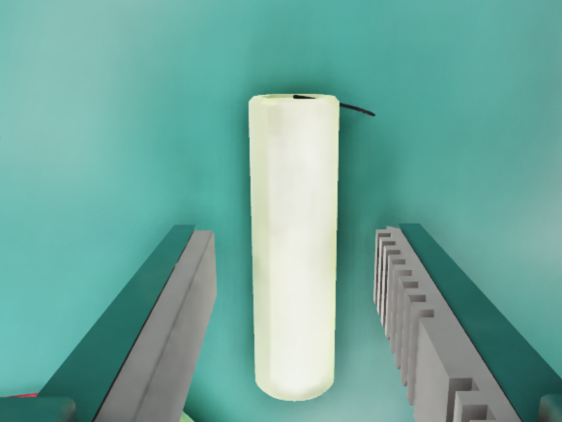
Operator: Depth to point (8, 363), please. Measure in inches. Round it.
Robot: 5
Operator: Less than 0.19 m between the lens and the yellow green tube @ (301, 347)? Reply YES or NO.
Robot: YES
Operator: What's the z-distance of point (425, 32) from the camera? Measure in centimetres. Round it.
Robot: 10
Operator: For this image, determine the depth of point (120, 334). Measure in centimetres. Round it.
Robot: 6
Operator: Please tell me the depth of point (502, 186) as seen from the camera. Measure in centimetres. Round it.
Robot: 11
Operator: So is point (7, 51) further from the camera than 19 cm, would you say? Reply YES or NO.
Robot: NO
